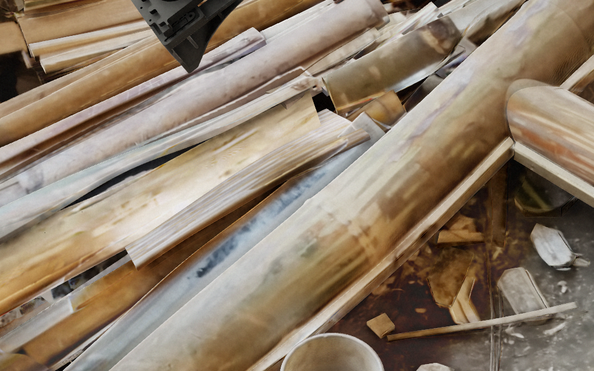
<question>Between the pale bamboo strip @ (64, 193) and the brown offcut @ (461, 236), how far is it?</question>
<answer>0.42 m</answer>
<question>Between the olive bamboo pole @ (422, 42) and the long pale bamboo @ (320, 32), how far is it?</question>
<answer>0.11 m</answer>
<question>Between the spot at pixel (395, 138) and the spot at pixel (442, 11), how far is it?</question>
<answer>0.22 m</answer>
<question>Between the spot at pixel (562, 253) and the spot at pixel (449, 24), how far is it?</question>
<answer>0.27 m</answer>
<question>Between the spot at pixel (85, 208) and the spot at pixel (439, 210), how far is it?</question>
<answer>0.36 m</answer>
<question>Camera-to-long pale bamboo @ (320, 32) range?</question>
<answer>2.17 m</answer>
